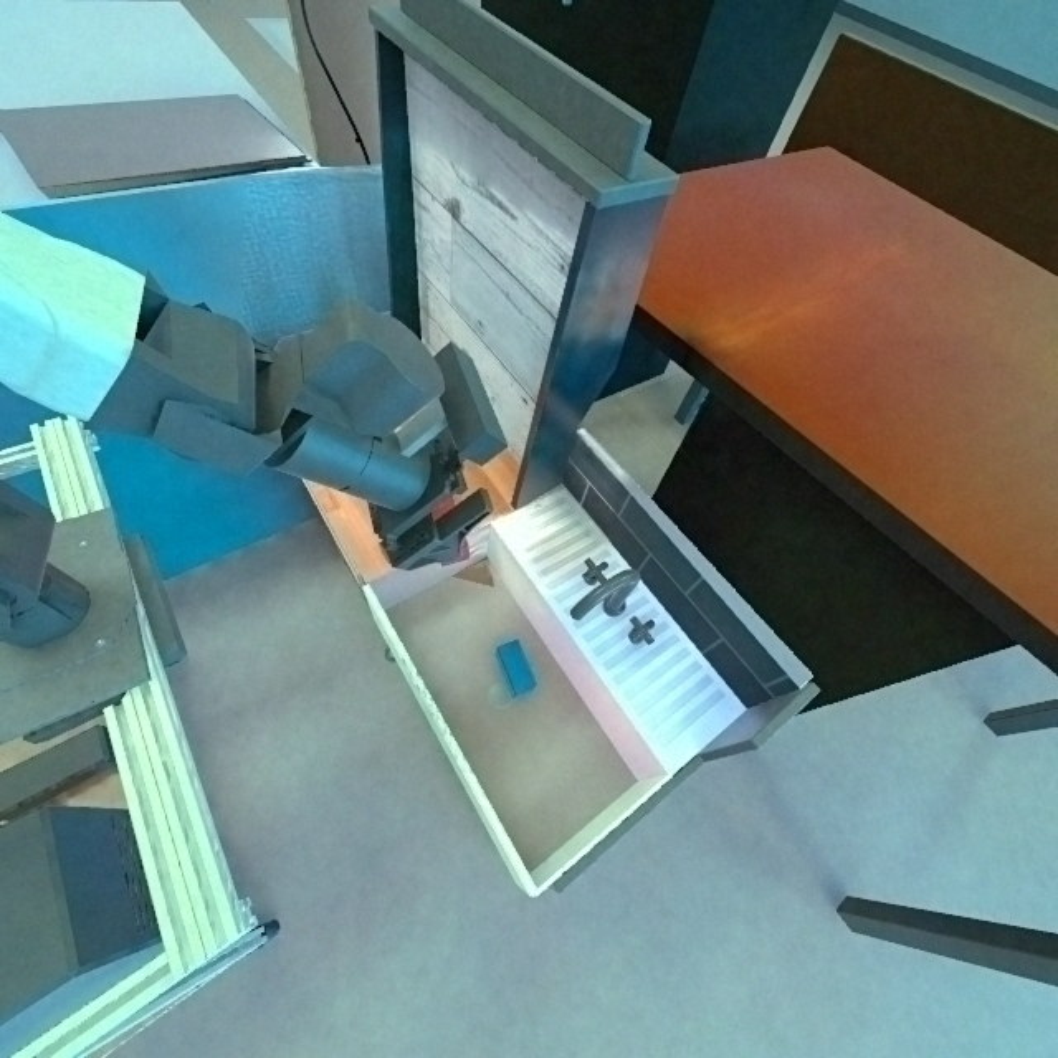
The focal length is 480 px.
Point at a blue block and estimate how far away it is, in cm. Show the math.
Pixel: (524, 685)
Edges: (504, 643), (526, 694)
Span in the image = √((526 - 504)² + (694 - 643)²) = 56 px
Real span ≈ 6.4 cm
Depth = focal length × real span / span in the image = 480 × 6.4 / 56 = 54.9 cm
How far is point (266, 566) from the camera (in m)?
1.091
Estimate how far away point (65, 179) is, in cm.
55.0
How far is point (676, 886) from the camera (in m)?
0.878
